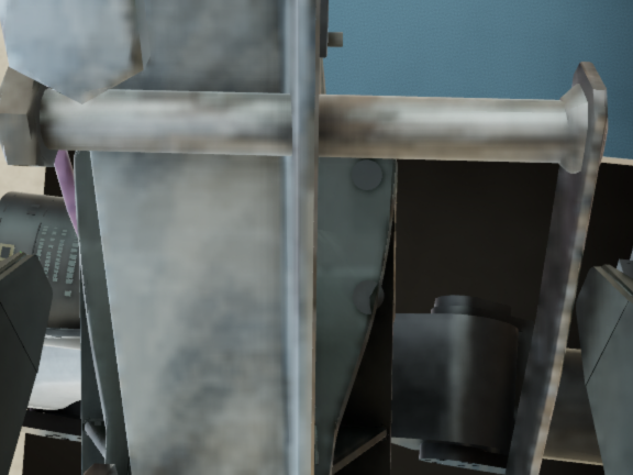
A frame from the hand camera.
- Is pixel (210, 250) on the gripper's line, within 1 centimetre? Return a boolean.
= False
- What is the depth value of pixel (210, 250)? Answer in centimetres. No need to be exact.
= 16
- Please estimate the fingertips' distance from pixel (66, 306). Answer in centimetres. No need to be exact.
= 21
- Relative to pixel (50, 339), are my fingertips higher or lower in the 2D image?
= Higher
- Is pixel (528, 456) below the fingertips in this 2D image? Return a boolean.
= True
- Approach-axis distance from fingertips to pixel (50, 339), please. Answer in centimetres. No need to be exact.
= 9
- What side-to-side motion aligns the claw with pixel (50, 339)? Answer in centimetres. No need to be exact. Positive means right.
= -10
